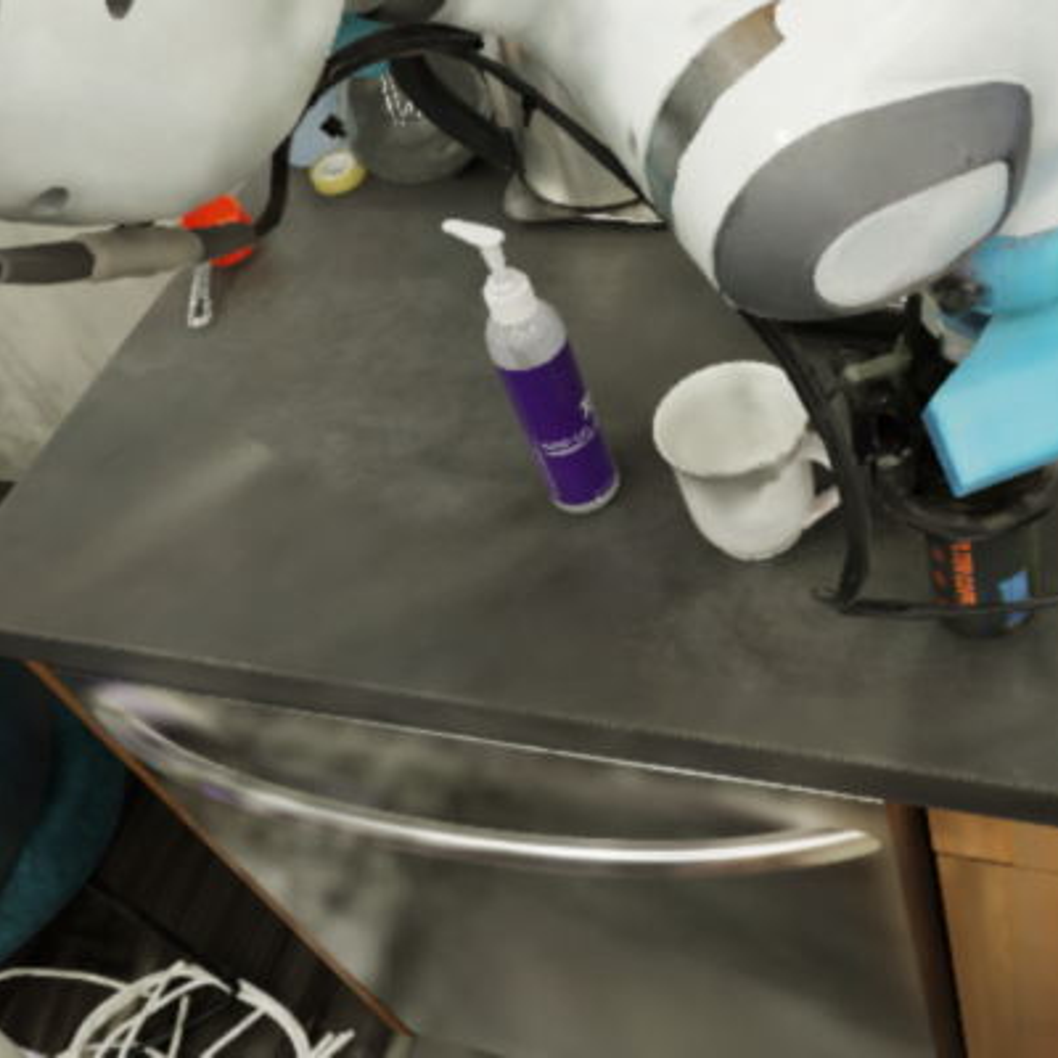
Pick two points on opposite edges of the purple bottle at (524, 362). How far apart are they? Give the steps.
Actual size ≈ 4.6 cm
Edges: (497, 373), (571, 346)
Size in pixels = sqrt((571 - 497)^2 + (373 - 346)^2) = 79 px
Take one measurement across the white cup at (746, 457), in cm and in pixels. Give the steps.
Actual size ≈ 11.7 cm
Edges: (703, 370), (790, 545)
Size in pixels = sqrt((790 - 703)^2 + (545 - 370)^2) = 195 px
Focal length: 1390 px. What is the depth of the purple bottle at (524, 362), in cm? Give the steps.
Distance from the camera = focal length * actual size / size in pixels = 1390 * 4.6 / 79 = 80.9 cm
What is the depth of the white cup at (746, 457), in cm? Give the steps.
Distance from the camera = focal length * actual size / size in pixels = 1390 * 11.7 / 195 = 83.4 cm
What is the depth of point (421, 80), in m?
1.039
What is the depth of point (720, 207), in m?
0.418
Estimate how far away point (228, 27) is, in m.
0.272
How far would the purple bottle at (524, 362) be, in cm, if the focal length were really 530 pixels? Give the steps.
Distance from the camera = focal length * actual size / size in pixels = 530 * 4.6 / 79 = 30.9 cm
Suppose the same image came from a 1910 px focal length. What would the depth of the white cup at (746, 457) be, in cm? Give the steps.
Distance from the camera = focal length * actual size / size in pixels = 1910 * 11.7 / 195 = 114.6 cm
